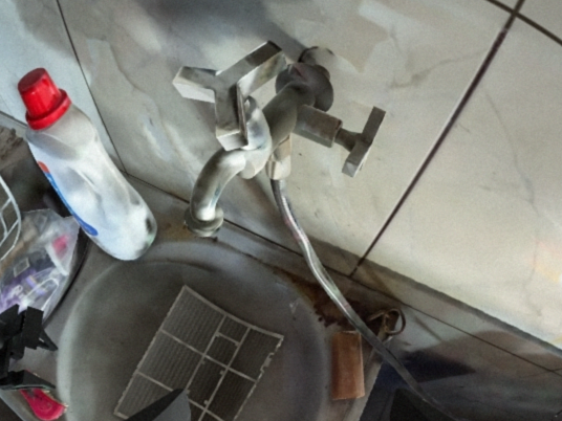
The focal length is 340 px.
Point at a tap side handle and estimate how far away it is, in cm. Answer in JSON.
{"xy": [361, 147], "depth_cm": 22.2}
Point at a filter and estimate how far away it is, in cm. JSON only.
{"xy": [224, 350], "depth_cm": 63.9}
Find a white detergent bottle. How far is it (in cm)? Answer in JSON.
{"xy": [94, 206], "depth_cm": 45.1}
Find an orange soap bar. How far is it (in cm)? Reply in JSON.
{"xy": [345, 377], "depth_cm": 45.8}
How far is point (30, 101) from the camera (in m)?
0.288
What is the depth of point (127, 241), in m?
0.495
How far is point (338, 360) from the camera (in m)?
0.479
